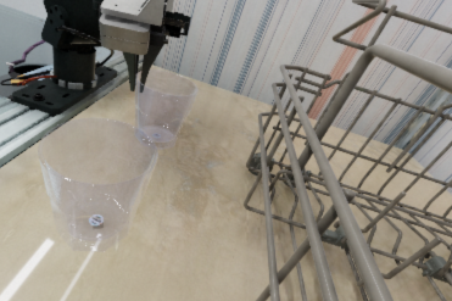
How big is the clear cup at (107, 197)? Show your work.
Real size ≈ 10.9 cm
Edges: (90, 118), (117, 242)
Size in pixels = sqrt((117 - 90)^2 + (242 - 118)^2) = 127 px
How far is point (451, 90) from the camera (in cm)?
6.8
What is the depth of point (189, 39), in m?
0.675
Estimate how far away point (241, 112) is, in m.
0.549
